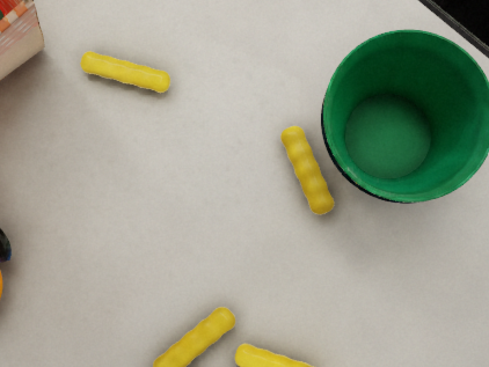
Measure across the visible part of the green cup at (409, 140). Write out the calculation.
Physical size ≈ 8.0 cm
Edge pixels: (409, 28), (409, 202)
Size in the image = 202 - 28 = 174 px
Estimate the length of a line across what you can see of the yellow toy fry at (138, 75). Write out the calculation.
Physical size ≈ 5.3 cm
Edge pixels: (81, 59), (170, 84)
Size in the image = √((170 - 81)² + (84 - 59)²) = 92 px
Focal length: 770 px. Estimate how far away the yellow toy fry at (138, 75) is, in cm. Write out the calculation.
Depth = focal length × physical size / size in the image = 770 × 5.3 / 92 = 44.4 cm
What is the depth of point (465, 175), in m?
0.35
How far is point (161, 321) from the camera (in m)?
0.44
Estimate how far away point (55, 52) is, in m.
0.46
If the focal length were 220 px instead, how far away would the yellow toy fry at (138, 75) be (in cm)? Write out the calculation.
Depth = focal length × physical size / size in the image = 220 × 5.3 / 92 = 12.7 cm
